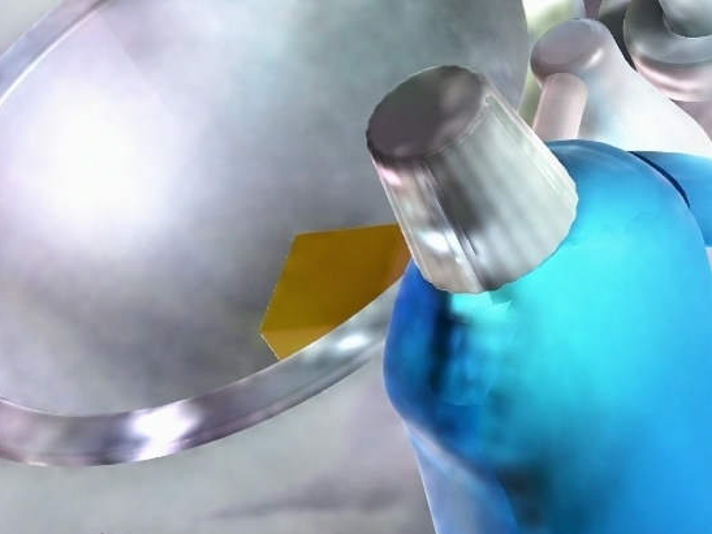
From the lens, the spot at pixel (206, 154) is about 71.1 cm away.
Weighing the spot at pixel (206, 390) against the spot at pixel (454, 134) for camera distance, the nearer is the spot at pixel (454, 134).
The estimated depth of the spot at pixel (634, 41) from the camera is 56.7 cm.
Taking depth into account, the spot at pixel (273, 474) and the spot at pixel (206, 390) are 11.8 cm apart.
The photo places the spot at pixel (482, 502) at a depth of 43.4 cm.
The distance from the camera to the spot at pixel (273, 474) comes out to 56.9 cm.
